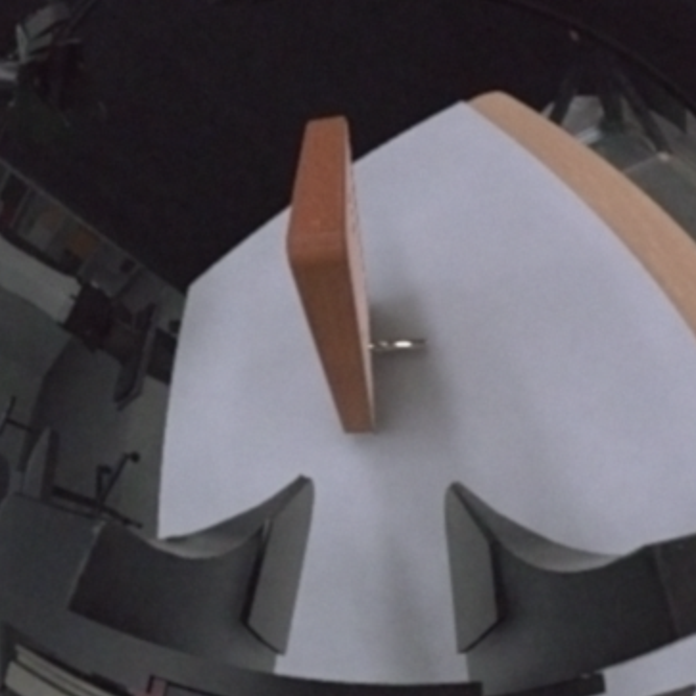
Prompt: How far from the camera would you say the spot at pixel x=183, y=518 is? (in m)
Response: 0.341 metres

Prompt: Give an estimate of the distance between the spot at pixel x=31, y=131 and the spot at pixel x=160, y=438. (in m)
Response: 1.568 metres

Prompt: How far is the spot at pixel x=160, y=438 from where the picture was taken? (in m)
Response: 1.604 metres

